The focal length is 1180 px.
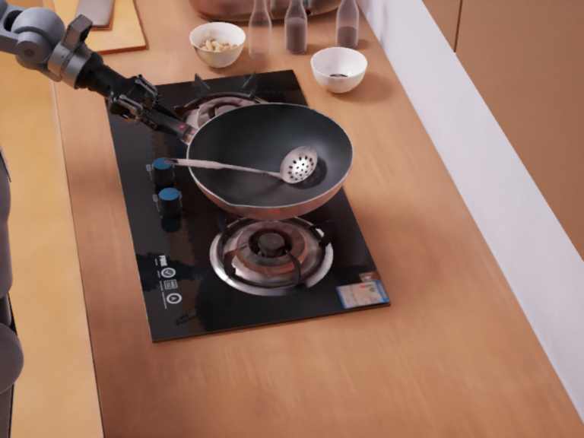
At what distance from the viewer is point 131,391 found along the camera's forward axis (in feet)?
6.01

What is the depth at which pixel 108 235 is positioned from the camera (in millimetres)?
2113

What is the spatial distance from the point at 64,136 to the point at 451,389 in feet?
3.14

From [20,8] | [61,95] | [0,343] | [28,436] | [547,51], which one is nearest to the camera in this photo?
[547,51]

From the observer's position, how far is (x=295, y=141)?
6.914 ft

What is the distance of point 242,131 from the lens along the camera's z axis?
2107 millimetres

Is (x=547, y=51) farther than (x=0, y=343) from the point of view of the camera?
No

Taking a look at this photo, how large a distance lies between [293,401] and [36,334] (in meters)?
1.47

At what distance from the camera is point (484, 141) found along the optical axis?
80.98 inches

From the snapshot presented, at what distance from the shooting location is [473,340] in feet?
6.32

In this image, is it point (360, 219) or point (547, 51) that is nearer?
point (547, 51)

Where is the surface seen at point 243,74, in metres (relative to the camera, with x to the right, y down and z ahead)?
(-0.103, -0.308, 2.516)

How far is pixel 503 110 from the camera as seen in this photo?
0.85 meters

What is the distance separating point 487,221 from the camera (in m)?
2.09

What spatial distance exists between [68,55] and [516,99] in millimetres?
1337

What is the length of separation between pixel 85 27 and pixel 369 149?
620 mm

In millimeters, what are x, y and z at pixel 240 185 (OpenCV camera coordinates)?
(-89, -58, 2056)

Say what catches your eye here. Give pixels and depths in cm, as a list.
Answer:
- pepper bottle (298, 41): 255.1 cm
- glass bottle (261, 23): 250.2 cm
- white bowl (328, 61): 249.3 cm
- steel slotted spoon (297, 151): 208.7 cm
